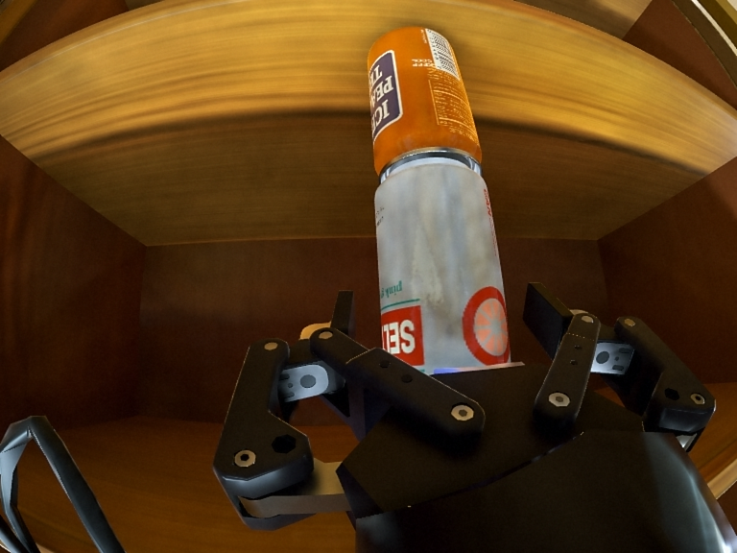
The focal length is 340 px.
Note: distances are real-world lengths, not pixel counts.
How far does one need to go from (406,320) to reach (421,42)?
15.4 centimetres

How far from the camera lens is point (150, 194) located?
0.348 meters

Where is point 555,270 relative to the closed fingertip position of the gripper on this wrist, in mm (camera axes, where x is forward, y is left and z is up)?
(389, -305, 21)

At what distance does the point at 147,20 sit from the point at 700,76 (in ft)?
2.144

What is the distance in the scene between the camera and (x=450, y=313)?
126 millimetres

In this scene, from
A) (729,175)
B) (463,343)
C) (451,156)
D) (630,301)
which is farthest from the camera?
(630,301)

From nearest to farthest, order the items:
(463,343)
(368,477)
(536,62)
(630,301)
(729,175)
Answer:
(368,477)
(463,343)
(536,62)
(729,175)
(630,301)

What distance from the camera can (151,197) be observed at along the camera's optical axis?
1.164 feet

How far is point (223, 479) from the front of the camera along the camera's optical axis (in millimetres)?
61

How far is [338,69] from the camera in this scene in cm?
21.0

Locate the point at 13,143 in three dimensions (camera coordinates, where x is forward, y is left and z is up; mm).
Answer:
(191, 358, 134)

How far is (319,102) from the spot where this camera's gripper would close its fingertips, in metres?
0.179

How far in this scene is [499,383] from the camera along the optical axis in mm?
90

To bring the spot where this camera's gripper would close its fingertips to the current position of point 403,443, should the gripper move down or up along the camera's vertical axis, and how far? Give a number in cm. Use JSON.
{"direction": "down", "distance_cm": 2.9}

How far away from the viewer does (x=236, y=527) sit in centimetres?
14.8

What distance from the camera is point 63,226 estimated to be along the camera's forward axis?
295 mm

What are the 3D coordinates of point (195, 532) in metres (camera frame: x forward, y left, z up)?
(0.133, 0.095, -0.140)

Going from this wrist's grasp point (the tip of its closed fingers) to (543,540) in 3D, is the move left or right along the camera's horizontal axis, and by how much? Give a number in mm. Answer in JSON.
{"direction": "left", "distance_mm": 16}

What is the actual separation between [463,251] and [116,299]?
0.506 m

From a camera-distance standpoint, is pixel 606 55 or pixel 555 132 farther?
pixel 555 132

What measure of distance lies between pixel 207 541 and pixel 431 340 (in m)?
0.156

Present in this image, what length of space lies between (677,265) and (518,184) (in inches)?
12.41

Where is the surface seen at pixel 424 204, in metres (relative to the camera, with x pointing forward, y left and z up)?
(0.138, -0.023, 0.030)

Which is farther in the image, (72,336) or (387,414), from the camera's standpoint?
(72,336)

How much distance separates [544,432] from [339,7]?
0.736ft

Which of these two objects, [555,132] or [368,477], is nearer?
[368,477]

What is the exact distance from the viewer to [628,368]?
111 mm
